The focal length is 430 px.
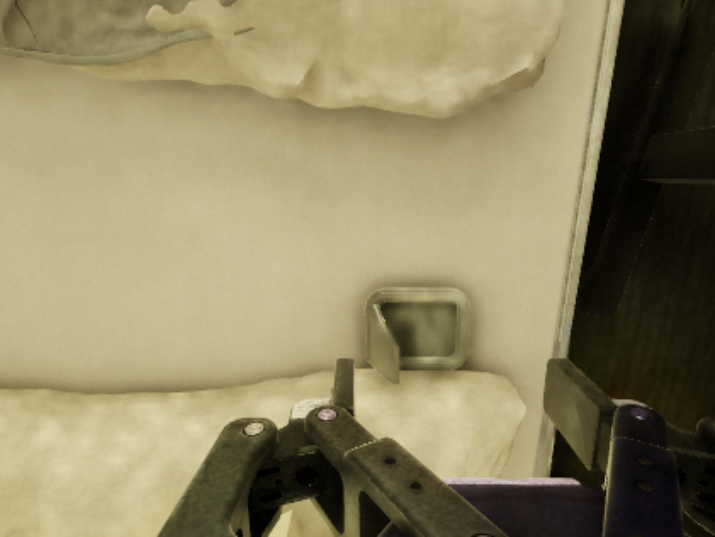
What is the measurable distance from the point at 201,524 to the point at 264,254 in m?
0.150

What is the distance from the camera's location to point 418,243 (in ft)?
0.702

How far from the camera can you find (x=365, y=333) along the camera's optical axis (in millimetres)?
215

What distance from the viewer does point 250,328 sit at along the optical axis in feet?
0.737

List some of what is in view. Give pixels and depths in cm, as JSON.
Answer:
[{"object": "small square tray", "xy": [423, 327], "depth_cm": 21.9}]

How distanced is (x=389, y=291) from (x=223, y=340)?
91 millimetres

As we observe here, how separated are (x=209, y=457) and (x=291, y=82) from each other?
12.4cm

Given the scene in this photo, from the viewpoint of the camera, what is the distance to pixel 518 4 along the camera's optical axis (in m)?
0.143

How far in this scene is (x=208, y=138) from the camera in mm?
206

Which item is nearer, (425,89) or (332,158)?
(425,89)

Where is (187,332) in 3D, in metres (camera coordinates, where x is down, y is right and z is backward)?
(0.034, -0.088, -0.226)

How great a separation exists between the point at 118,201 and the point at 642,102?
40.28 inches

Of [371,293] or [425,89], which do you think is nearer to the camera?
[425,89]

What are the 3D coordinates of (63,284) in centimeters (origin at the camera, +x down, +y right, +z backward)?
(0.9, -14.8, -22.2)

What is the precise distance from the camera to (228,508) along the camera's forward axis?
0.269 feet

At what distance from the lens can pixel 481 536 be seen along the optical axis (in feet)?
0.225

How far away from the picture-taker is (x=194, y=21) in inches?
5.70
